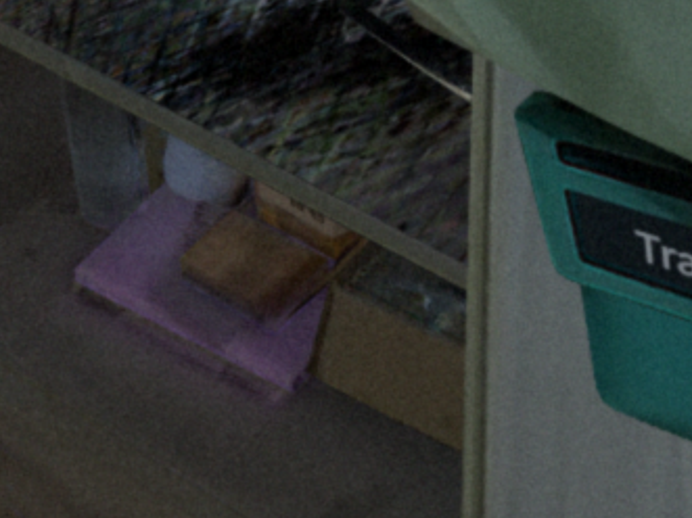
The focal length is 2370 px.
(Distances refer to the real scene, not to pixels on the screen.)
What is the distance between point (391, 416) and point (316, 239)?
15.4 centimetres

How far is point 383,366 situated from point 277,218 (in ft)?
0.541

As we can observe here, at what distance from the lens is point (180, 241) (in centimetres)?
153.6

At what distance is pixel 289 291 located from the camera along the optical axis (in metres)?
1.477

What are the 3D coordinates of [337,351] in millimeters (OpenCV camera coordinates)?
(-5, 56, 1429)

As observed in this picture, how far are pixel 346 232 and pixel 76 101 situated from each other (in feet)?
0.624

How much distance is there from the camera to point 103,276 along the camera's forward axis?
1516mm

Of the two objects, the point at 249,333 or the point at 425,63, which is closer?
the point at 425,63

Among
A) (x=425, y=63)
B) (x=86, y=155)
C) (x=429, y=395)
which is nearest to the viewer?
(x=425, y=63)

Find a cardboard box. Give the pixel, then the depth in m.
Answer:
(419, 345), 1.397 m

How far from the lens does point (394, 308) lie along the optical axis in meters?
1.410

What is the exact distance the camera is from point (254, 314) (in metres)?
1.484

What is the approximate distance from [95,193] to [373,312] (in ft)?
0.764

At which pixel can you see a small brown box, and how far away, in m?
[266, 289], 1.479 m

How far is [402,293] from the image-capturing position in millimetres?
1412

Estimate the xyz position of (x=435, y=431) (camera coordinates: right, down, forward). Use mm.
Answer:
(53, 102, 1403)

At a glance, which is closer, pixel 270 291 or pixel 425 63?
pixel 425 63

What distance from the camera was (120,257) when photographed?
1.527 m

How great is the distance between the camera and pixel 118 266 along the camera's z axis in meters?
1.522
